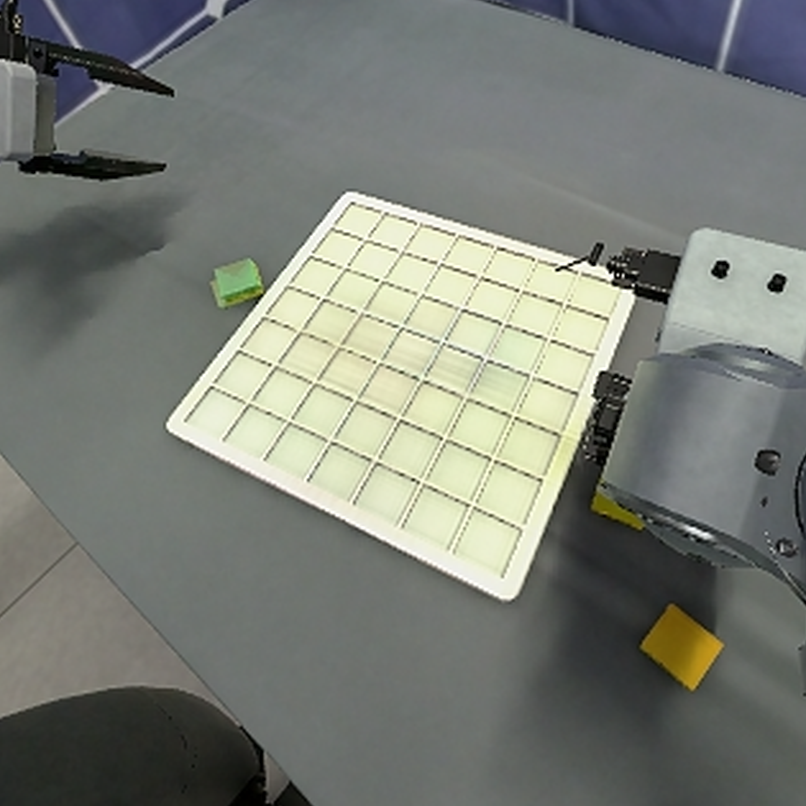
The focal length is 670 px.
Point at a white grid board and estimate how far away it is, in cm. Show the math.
Location: (472, 372)
Edges: (269, 291), (578, 446)
Apparent size = √((578 - 269)² + (446 - 291)²) = 346 px
Physical size ≈ 22.6 cm
Distance from the camera = focal length × physical size / apparent size = 670 × 22.6 / 346 = 43.8 cm
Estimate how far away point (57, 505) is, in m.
0.388
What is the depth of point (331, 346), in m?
0.433
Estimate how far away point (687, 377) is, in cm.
17.0
